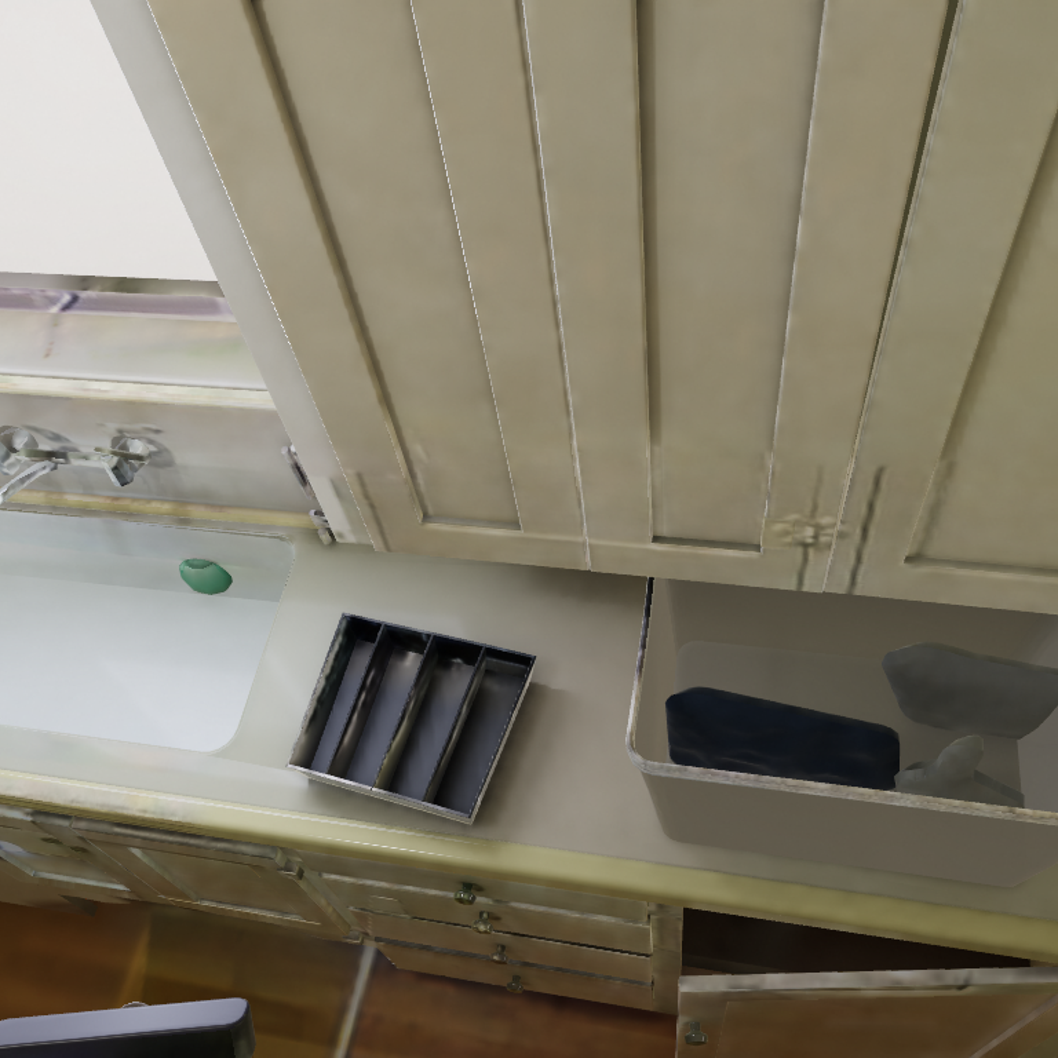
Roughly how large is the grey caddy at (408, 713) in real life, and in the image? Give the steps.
Physical size ≈ 24.3 cm
Edges: (315, 686), (505, 741)
Size in pixels = √((505 − 315)² + (741 − 686)²) = 198 px
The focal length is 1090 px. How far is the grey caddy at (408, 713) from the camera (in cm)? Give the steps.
Distance from the camera = focal length × physical size / size in pixels = 1090 × 24.3 / 198 = 133.8 cm
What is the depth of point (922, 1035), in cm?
150.8
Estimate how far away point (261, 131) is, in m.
0.67
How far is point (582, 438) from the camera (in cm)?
85.8
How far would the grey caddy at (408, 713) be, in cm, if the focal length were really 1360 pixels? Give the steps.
Distance from the camera = focal length × physical size / size in pixels = 1360 × 24.3 / 198 = 166.9 cm
